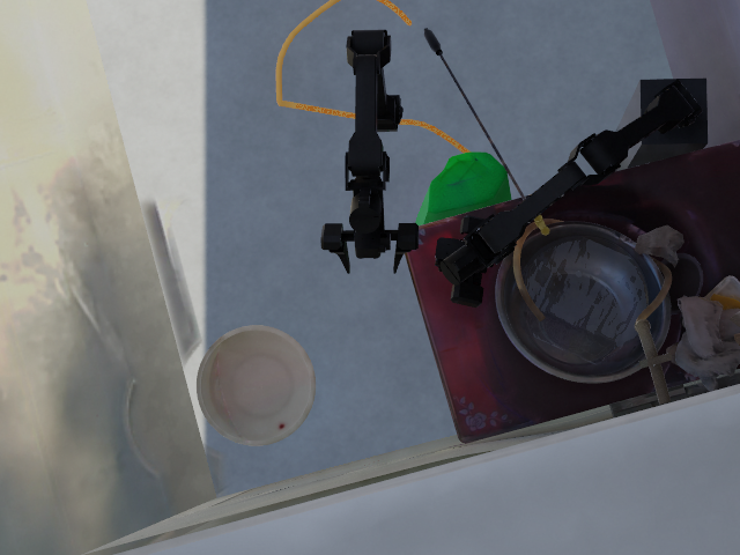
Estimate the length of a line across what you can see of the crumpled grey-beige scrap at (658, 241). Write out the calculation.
True size ≈ 8.8 cm
Edges: (640, 235), (678, 248)
Apparent size = √((678 − 640)² + (248 − 235)²) = 40 px
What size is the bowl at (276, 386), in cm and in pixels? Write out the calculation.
True size ≈ 32.9 cm
Edges: (256, 325), (256, 446)
Apparent size = 446 − 325 = 121 px
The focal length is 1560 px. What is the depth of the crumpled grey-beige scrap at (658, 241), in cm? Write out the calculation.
Distance from the camera = focal length × true size / apparent size = 1560 × 8.8 / 40 = 343.2 cm
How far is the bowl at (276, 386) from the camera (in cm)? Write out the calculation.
Distance from the camera = focal length × true size / apparent size = 1560 × 32.9 / 121 = 424.2 cm
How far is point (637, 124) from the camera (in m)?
3.108
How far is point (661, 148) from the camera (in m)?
3.393
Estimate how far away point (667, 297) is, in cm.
326.7
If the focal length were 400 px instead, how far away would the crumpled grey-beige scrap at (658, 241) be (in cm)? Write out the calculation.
Distance from the camera = focal length × true size / apparent size = 400 × 8.8 / 40 = 88.0 cm
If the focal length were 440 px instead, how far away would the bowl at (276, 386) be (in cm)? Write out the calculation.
Distance from the camera = focal length × true size / apparent size = 440 × 32.9 / 121 = 119.6 cm
